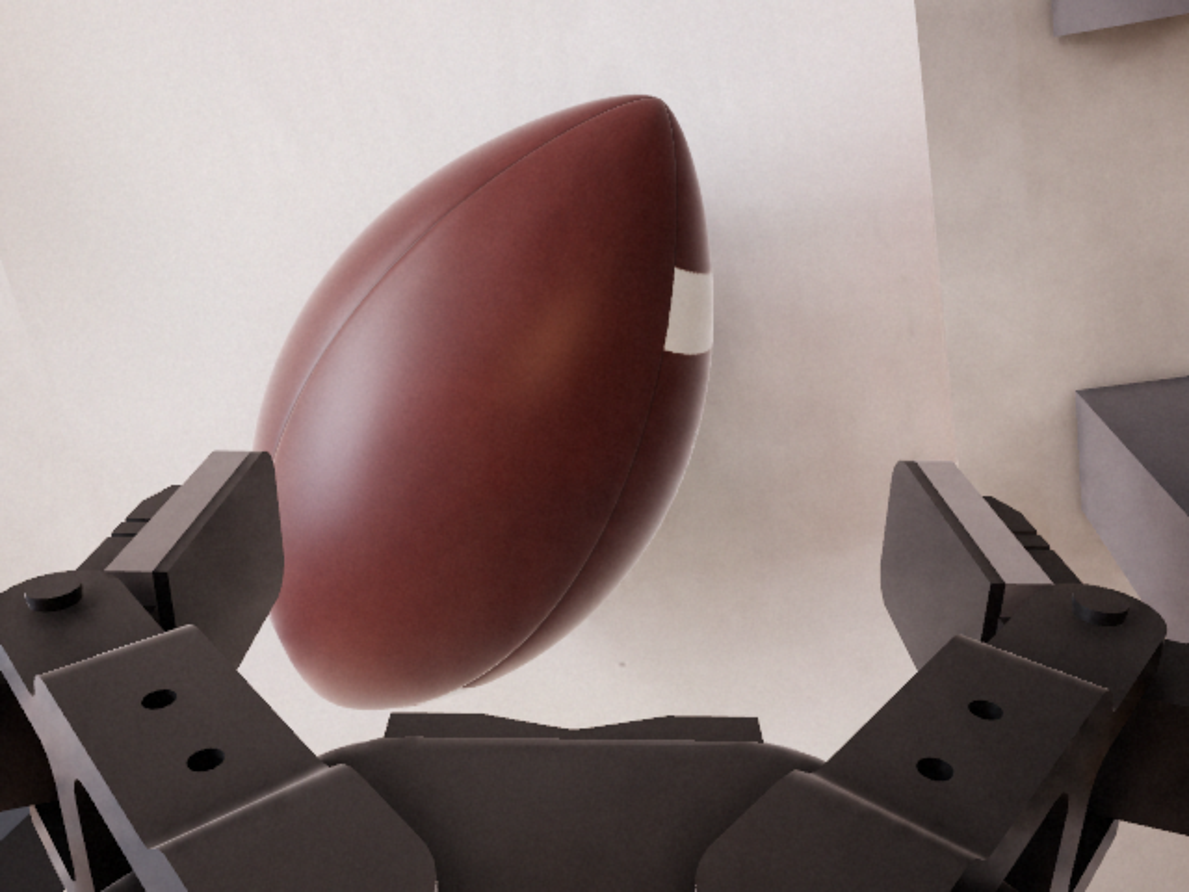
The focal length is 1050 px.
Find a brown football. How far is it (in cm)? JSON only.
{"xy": [439, 469], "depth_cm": 30.9}
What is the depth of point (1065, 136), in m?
1.048
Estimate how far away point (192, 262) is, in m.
0.464
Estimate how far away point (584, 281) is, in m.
0.307
